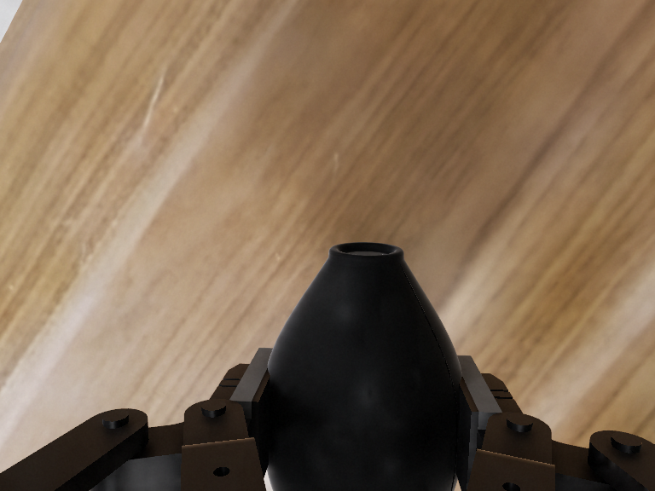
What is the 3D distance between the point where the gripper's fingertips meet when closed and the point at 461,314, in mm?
71

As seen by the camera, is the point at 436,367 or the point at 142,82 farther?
the point at 142,82

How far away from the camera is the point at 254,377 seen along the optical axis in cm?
13.2

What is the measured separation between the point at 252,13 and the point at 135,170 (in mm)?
73

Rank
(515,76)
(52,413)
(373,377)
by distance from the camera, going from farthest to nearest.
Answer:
1. (52,413)
2. (515,76)
3. (373,377)

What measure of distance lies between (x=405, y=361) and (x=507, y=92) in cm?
11.8

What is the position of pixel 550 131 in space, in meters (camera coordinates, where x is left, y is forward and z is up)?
(-0.080, 0.194, 0.041)

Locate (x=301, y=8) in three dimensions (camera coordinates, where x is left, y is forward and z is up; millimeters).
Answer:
(9, 193, 85)

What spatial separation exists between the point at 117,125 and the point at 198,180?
37 mm

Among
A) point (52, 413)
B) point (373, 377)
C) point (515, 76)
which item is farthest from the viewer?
point (52, 413)

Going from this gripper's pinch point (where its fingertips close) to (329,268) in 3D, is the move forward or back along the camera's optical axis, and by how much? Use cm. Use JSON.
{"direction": "back", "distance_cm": 2.0}

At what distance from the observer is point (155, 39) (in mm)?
198

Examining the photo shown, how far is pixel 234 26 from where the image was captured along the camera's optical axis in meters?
0.195

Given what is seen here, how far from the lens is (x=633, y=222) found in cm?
19.7

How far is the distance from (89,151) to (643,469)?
0.653 ft

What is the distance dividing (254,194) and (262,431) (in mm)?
103

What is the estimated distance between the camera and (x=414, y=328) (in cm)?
12.4

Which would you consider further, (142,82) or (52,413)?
(52,413)

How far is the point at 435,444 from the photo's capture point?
122 millimetres

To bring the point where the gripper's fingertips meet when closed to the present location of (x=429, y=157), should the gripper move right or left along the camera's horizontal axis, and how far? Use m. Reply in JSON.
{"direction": "right", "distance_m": 0.028}

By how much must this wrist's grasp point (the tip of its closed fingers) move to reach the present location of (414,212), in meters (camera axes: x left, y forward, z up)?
(-0.023, 0.051, 0.053)

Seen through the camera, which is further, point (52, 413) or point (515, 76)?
point (52, 413)

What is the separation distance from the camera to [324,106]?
19.8cm

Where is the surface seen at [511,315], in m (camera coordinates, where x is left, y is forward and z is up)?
(-0.070, 0.206, -0.027)

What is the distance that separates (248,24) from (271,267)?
0.090m

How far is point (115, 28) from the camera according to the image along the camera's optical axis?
198mm

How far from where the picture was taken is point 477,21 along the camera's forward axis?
18.9 cm
